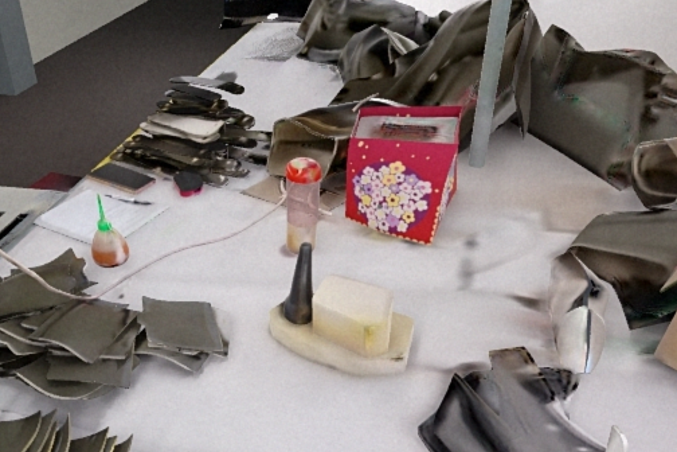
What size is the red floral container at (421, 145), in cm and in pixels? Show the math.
Actual size ≈ 28.3 cm
Edge pixels: (397, 236), (406, 106)
Apparent size = √((406 − 397)² + (236 − 106)²) = 130 px
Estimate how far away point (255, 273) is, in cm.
128.9
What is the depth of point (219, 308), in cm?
120.4
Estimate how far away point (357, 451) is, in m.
0.928
